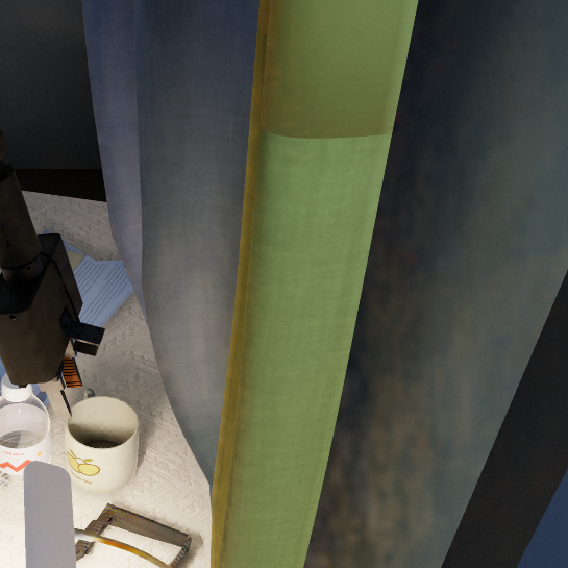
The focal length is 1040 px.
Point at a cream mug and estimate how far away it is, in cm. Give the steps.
Position in the image: (95, 470)
Endpoints: (98, 492), (103, 396)
Span in the image = √((103 - 98)² + (492 - 396)²) = 96 px
Real span ≈ 11.8 cm
Distance = focal length · real span / span in the image = 1040 · 11.8 / 96 = 127.8 cm
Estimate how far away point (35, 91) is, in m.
2.777
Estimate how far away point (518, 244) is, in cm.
65.2
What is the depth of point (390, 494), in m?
0.915
